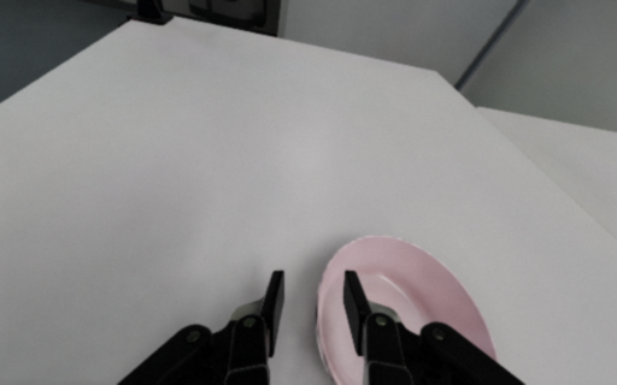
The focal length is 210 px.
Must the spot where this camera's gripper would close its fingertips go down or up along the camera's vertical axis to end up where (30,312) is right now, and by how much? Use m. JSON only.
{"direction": "down", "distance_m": 0.021}

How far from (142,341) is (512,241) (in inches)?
15.13

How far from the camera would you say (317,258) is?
0.656 feet

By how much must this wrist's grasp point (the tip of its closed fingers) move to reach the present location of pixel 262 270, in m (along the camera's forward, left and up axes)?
(0.052, 0.043, -0.010)

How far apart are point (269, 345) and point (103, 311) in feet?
0.435

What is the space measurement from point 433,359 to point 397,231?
0.574 feet

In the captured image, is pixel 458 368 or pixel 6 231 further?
pixel 6 231

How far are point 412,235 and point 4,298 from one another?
0.330 metres

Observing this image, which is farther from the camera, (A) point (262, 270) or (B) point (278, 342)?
(A) point (262, 270)

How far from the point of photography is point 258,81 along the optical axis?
1.295ft

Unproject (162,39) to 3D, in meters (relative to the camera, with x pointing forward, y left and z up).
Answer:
(0.423, 0.289, 0.303)

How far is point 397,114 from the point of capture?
42.3 centimetres

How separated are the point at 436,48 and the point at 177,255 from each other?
1379 millimetres

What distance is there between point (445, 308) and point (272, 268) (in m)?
0.142

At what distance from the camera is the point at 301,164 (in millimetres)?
277

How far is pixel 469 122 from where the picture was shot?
18.63 inches

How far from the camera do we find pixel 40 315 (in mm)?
137

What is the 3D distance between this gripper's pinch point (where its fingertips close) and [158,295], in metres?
0.117

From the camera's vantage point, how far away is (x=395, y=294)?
19.0 cm

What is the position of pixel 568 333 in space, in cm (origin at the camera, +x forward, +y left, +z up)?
(20.3, -24.6, -13.4)

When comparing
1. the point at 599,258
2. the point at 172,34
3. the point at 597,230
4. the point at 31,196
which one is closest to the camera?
the point at 31,196

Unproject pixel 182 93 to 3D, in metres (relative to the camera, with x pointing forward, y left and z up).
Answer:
(0.322, 0.189, 0.149)

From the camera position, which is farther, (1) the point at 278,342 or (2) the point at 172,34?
(2) the point at 172,34

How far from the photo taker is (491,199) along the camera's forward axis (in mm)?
312

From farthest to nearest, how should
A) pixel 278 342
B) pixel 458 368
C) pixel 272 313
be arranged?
pixel 278 342, pixel 272 313, pixel 458 368

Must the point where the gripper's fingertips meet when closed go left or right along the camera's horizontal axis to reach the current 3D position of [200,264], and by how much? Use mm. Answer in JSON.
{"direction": "left", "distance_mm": 92}

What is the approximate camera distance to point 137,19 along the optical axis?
0.452 meters
